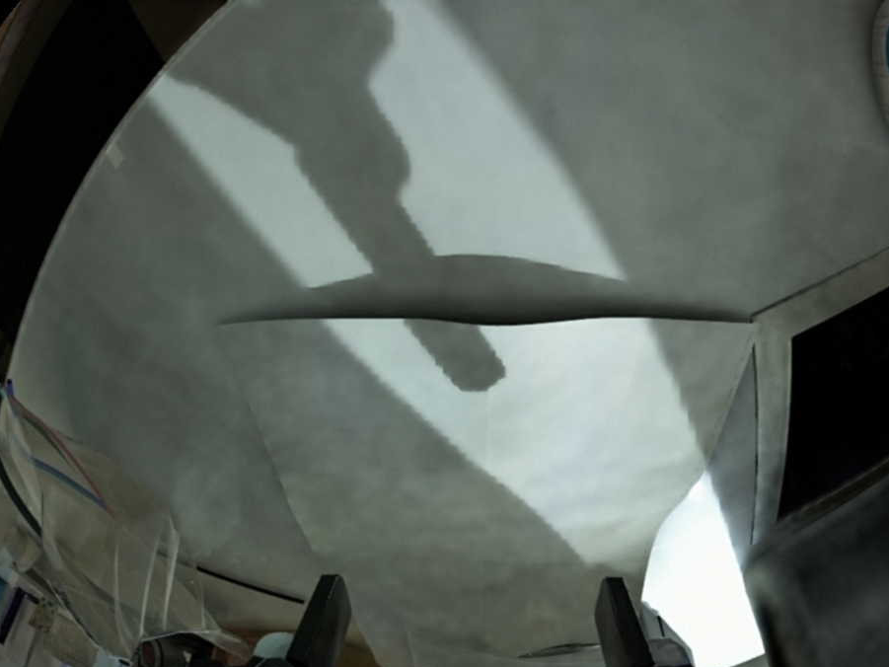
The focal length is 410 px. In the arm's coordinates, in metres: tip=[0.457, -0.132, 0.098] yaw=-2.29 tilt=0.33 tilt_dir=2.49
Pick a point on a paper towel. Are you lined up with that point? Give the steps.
Paper towel: pixel (475, 499)
Where the gripper would land: (471, 496)
Gap right in the image ≈ 0.001 m
Gap up in the image ≈ -0.003 m
Image right, in the arm's axes = (cos(yaw), sin(yaw)) = (cos(-2.29), sin(-2.29)) = (-0.659, -0.752)
Image up, in the arm's axes = (-sin(yaw), cos(yaw)) = (0.752, -0.659)
Move = gap right * image right + gap up * image up = 0.001 * (-0.659, -0.752) + (-0.003) * (0.752, -0.659) = (-0.003, 0.001) m
Target = tip + move = (0.457, -0.132) + (-0.003, 0.001) = (0.454, -0.131) m
Distance to move = sqrt((-0.003)^2 + 0.001^2) = 0.003 m
Lined up (within 0.02 m)? 0.003 < 0.02, so yes
